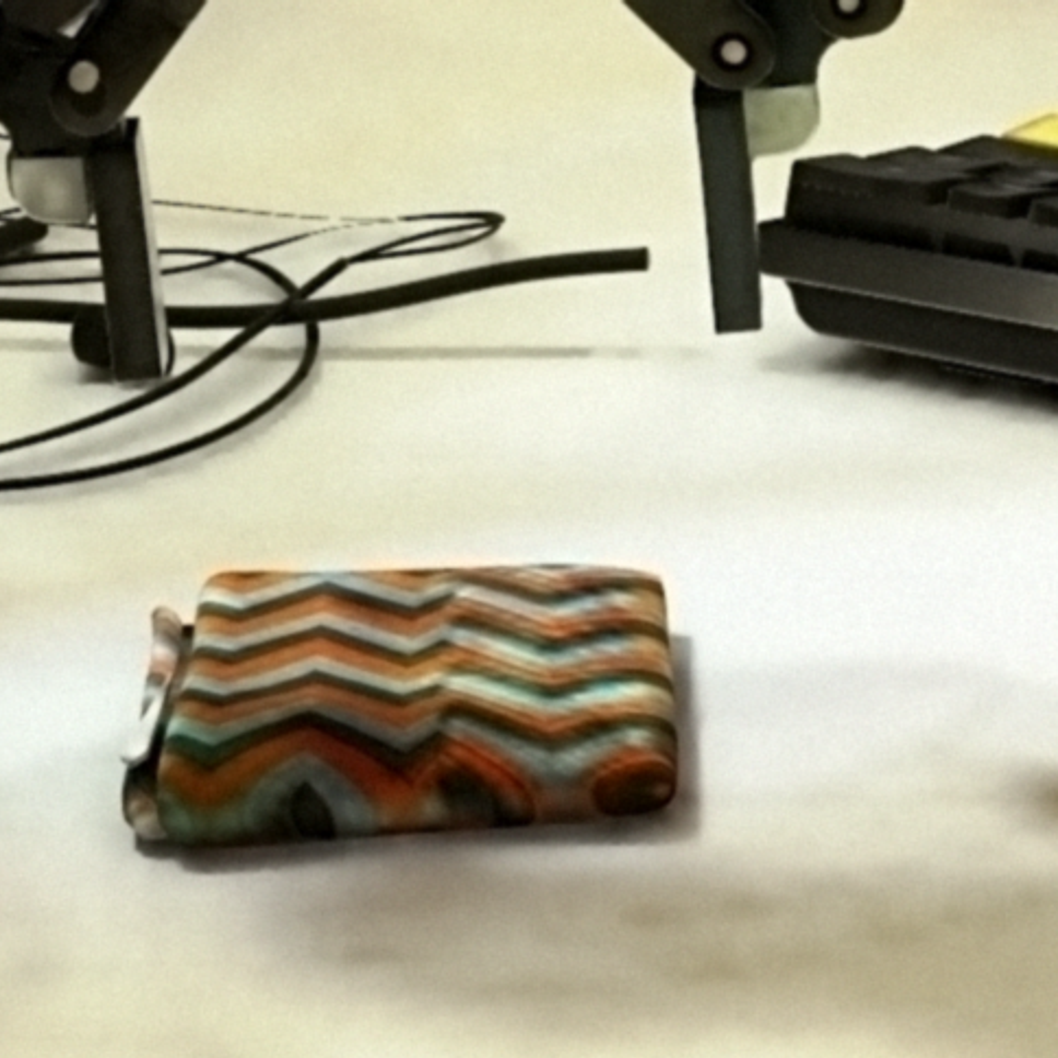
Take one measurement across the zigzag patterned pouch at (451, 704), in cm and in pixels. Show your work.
True size ≈ 8.3 cm
Opposite edges: (142, 711), (675, 699)
Size in the image = √((675 - 142)² + (711 - 699)²) = 533 px
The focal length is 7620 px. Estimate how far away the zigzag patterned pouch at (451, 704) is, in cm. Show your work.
Distance from the camera = focal length × true size / size in the image = 7620 × 8.3 / 533 = 118.7 cm
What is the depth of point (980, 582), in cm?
125.8
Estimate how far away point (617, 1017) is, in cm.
108.1
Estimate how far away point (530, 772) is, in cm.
115.2
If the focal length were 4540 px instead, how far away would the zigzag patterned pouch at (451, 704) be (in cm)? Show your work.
Distance from the camera = focal length × true size / size in the image = 4540 × 8.3 / 533 = 70.7 cm
